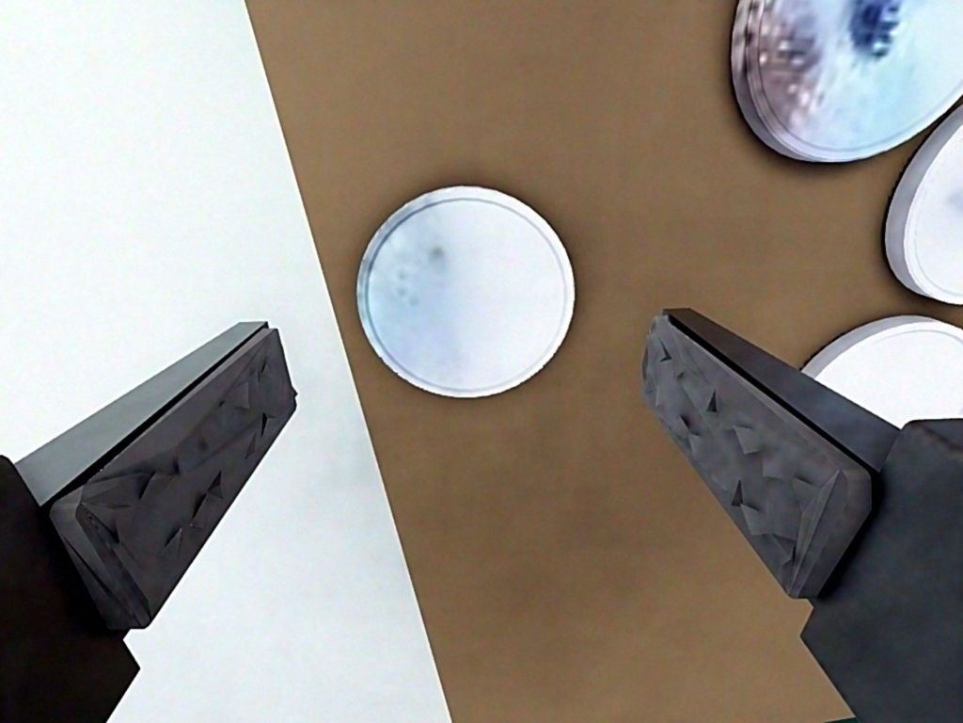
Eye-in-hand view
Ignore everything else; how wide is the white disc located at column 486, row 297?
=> Just about 4.9 cm.
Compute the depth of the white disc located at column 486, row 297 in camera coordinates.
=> Estimated at 9.7 cm.
